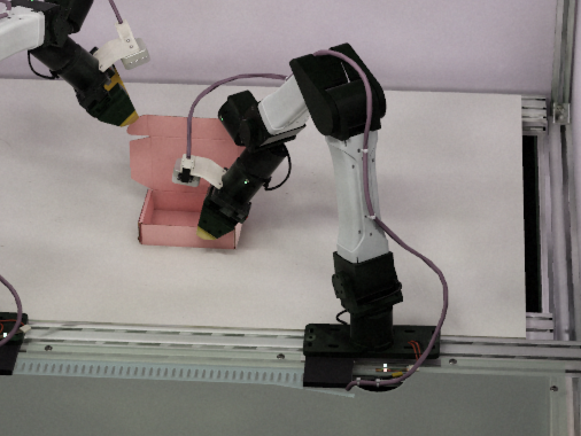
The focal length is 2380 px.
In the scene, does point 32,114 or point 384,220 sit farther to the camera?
point 32,114

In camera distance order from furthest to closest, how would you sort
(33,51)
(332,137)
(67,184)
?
(67,184), (33,51), (332,137)

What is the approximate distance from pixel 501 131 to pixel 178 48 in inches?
23.21

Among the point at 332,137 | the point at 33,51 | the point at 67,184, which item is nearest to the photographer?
the point at 332,137

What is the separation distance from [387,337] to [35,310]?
545 mm

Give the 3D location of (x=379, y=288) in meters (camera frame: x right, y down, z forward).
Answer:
(0.129, 0.102, 3.439)

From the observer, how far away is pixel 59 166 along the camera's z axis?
3931mm

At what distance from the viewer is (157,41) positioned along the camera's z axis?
4154 millimetres

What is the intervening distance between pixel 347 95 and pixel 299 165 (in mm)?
622

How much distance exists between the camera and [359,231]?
11.124 feet

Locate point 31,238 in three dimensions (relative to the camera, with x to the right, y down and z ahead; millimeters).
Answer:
(-409, 32, 3758)

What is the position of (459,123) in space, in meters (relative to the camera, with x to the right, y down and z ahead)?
(0.287, -0.161, 4.034)

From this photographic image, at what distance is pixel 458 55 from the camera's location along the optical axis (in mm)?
4127

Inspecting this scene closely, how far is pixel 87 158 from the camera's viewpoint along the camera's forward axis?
3951 mm

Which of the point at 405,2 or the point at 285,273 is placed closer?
the point at 285,273

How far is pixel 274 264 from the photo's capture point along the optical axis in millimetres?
3692

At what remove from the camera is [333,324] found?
352.6 cm

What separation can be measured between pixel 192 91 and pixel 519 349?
90.3 centimetres

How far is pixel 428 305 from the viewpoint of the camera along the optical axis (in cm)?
359.8

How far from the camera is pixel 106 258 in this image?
370.9cm

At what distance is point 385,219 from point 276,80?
492 mm

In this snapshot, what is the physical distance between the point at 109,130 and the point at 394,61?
20.31 inches
